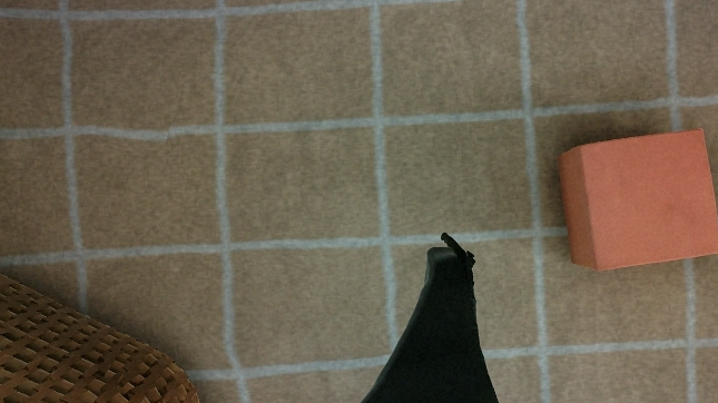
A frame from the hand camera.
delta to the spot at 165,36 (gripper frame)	11.4 centimetres to the left, 0.6 centimetres up and 13.8 centimetres forward.
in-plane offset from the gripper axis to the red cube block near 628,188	2.3 centimetres to the right and 2.1 centimetres down.
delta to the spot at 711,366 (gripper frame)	6.0 centimetres to the right, 8.6 centimetres down and 7.5 centimetres forward.
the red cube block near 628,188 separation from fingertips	8.1 centimetres.
